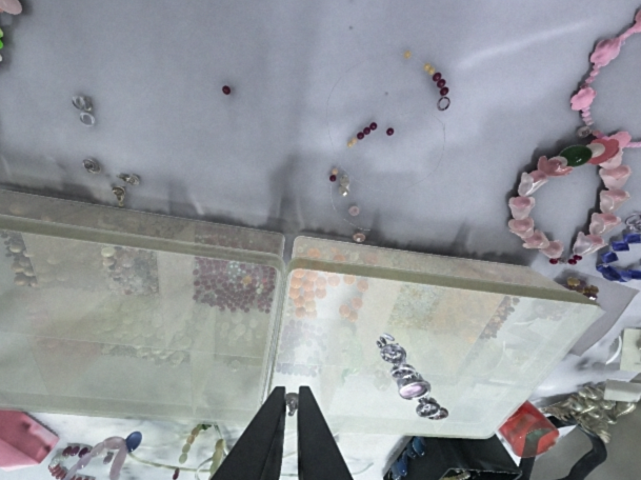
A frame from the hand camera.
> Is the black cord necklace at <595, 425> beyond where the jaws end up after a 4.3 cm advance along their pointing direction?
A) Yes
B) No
A
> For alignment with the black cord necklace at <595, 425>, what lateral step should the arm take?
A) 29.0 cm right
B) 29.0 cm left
A
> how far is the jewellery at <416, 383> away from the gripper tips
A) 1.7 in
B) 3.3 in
B
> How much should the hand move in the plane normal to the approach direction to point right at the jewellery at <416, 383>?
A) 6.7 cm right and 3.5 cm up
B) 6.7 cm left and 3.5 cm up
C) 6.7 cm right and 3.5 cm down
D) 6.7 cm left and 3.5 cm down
C
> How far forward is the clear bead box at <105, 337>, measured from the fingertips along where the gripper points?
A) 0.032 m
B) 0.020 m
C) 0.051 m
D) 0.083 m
A
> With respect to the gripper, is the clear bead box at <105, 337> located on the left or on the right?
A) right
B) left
B
